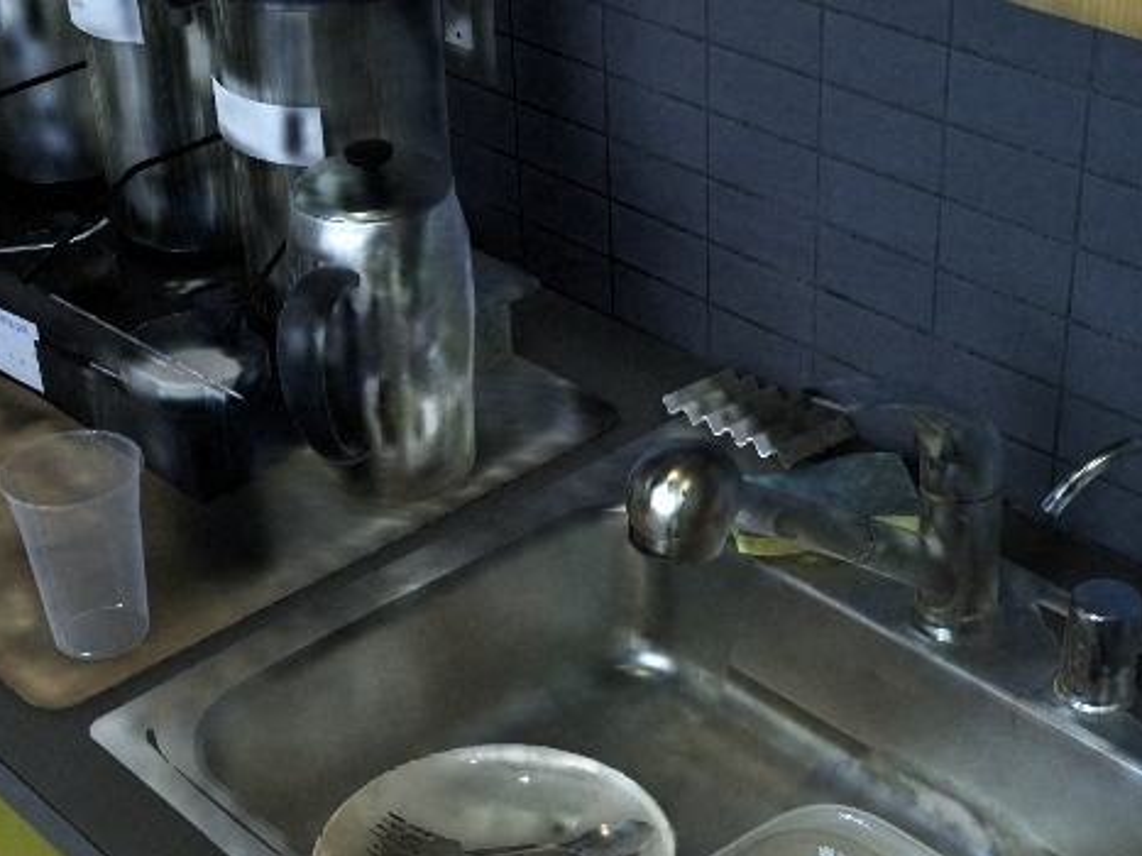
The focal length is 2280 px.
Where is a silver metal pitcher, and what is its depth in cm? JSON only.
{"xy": [358, 306], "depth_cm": 139.9}
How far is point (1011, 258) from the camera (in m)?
1.354
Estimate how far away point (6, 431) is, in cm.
161.7
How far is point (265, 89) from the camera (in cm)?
145.5
